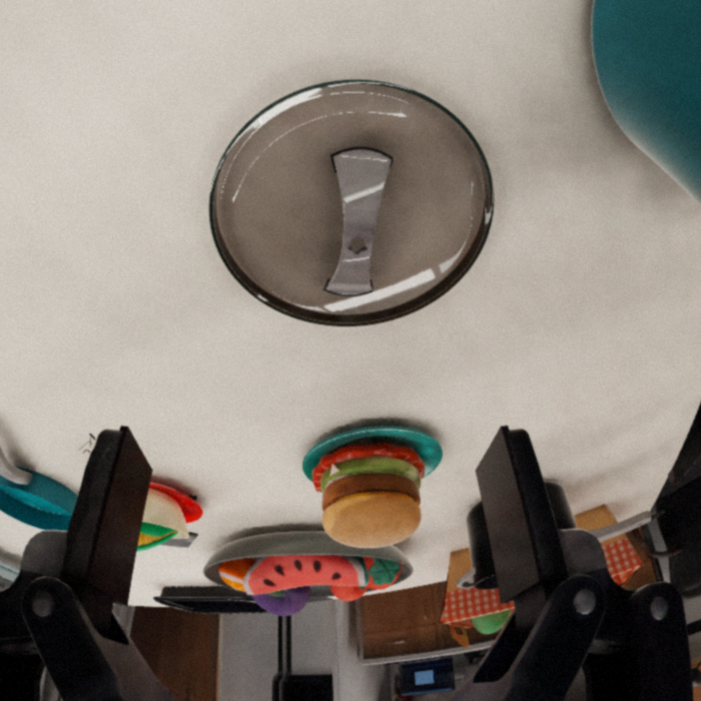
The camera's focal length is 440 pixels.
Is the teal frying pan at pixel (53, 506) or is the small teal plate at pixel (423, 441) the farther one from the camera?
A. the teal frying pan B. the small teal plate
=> A
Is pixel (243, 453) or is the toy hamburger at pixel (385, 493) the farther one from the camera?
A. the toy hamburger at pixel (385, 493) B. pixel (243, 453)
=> B
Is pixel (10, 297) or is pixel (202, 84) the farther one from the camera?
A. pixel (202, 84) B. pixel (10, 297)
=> B
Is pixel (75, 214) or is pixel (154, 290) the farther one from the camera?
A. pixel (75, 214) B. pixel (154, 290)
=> B
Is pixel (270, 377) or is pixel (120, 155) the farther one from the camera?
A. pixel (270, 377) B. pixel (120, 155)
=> A
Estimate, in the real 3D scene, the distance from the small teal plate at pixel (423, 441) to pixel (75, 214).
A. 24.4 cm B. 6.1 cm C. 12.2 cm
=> A
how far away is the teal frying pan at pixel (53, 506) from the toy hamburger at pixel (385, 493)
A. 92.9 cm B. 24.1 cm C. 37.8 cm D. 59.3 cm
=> C
